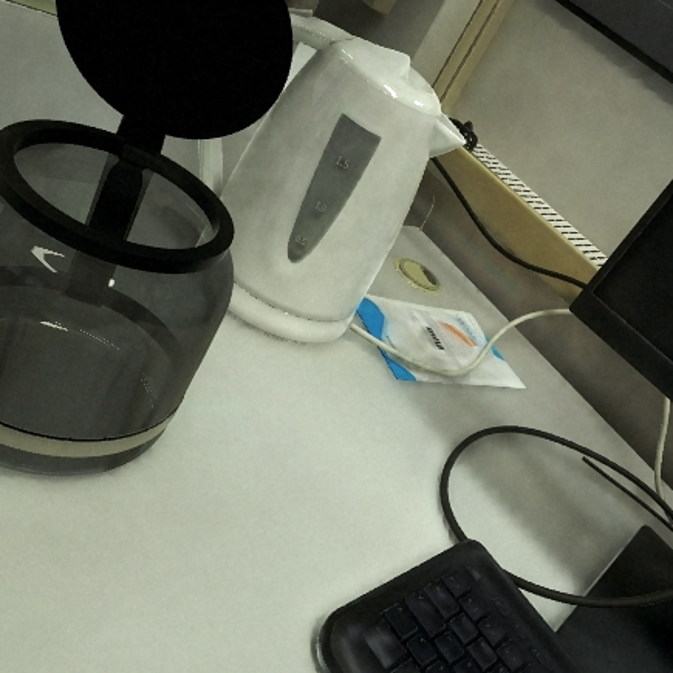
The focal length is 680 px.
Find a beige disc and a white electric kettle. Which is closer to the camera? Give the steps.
Beige disc: pixel (406, 265), depth: about 86.8 cm
White electric kettle: pixel (370, 132), depth: about 51.4 cm
Depths: 51.4 < 86.8
Closer to the camera: white electric kettle
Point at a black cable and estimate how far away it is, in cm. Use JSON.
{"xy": [607, 604], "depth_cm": 48.1}
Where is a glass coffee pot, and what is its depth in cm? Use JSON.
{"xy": [17, 285], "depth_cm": 30.2}
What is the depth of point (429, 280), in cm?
89.9
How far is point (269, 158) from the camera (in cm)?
53.7
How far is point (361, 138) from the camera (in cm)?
51.5
